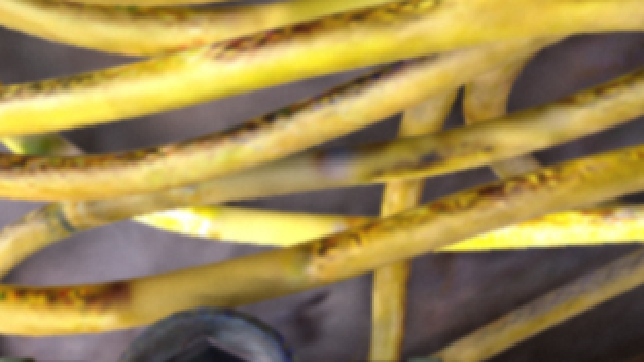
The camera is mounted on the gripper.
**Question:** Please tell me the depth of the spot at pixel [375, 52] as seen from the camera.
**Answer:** Depth: 7.5 centimeters.

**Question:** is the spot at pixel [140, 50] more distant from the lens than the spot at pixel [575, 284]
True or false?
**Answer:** false

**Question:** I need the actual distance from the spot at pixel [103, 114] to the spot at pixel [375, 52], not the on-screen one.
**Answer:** They're about 3.1 centimeters apart.

